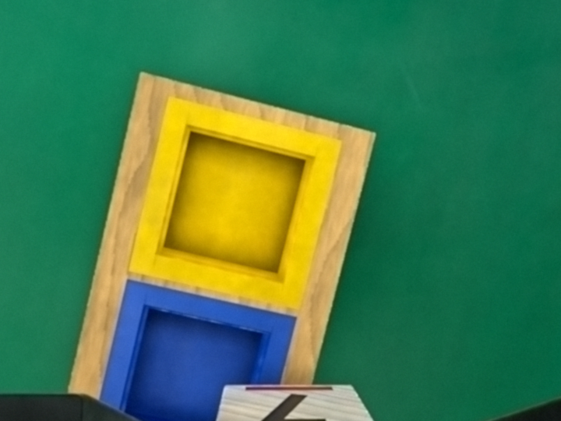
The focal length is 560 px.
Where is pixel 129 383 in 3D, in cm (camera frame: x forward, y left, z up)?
(14.4, 4.0, -4.6)

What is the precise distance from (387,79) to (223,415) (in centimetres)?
12.7

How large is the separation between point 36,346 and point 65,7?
4.38 inches

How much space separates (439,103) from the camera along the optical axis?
0.192 metres

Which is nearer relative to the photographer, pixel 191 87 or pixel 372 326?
pixel 191 87

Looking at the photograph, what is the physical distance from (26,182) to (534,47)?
6.94 inches

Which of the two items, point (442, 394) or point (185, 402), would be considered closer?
point (185, 402)

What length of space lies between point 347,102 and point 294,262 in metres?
0.071

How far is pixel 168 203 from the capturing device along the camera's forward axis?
0.137 m

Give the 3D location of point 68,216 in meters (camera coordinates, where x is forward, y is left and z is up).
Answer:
(0.181, 0.070, -0.002)

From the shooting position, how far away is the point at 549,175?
19.8cm

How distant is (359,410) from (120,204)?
0.073m

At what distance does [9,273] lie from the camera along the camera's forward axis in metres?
0.180

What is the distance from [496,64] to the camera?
0.193 m

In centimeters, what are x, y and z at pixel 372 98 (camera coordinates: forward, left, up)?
(18.9, -3.1, 3.8)

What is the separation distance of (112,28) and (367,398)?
152 mm

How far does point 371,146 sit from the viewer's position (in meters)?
0.141

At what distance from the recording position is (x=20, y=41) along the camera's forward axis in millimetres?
176

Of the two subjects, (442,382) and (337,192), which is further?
(442,382)

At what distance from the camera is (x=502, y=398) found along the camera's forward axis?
20.2 cm

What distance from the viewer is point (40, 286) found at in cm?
18.2
